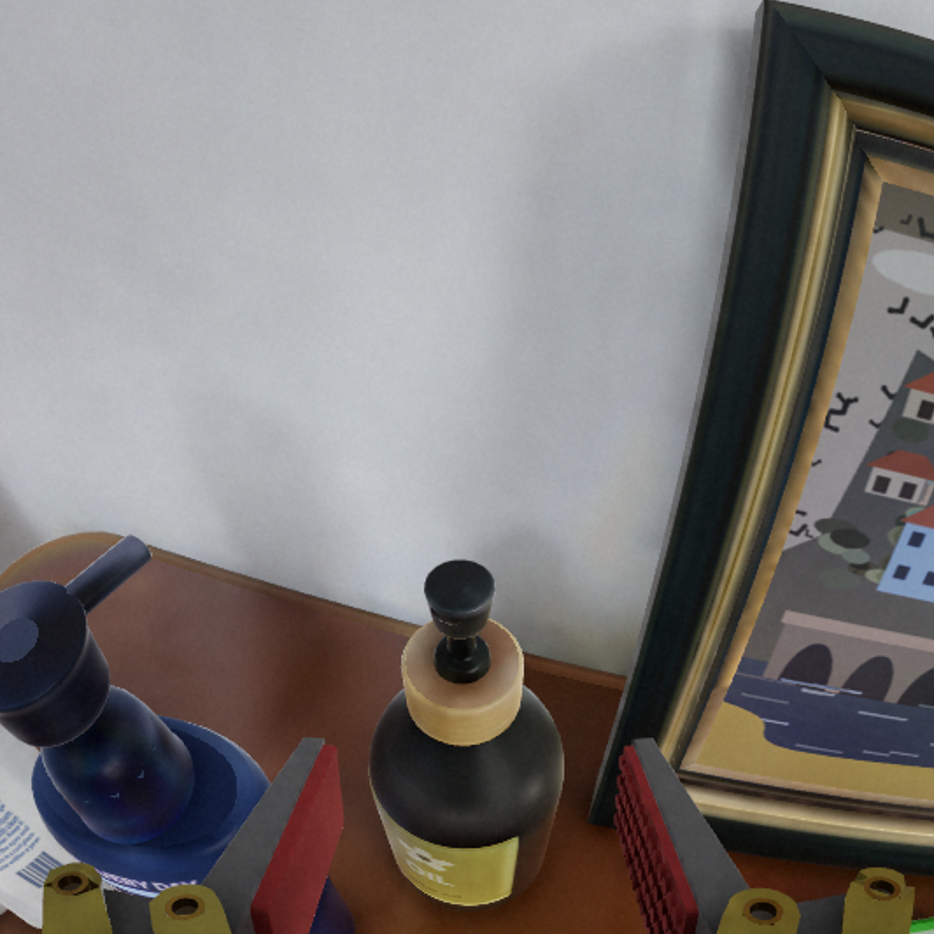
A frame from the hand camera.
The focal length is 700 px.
Report fingertip-to-surface at (740, 272) range. (in cm) A rough figure will do. Digits only.
Answer:
15
In its own camera frame, must the tool tip rise or drop to point straight at the surface at (803, 824)?
Answer:
down
How much lateral travel brings the tool tip in line with the surface at (803, 824)? (in cm) A rough figure will do. Digits only. Use signs: + is right.
Answer:
+16
How far must you still advance to be level with the surface at (803, 824)? (in cm) A rough figure will do. Digits only.
Answer:
13
